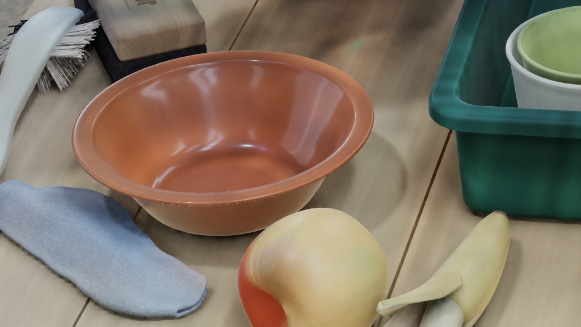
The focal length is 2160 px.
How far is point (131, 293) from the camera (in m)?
1.100
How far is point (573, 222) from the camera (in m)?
1.145
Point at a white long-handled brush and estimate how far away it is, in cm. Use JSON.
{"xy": [55, 28], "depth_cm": 131.4}
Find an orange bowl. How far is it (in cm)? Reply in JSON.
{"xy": [208, 124], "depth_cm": 122.9}
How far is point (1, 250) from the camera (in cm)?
116.5
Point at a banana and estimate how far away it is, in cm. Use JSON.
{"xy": [488, 247], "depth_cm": 108.6}
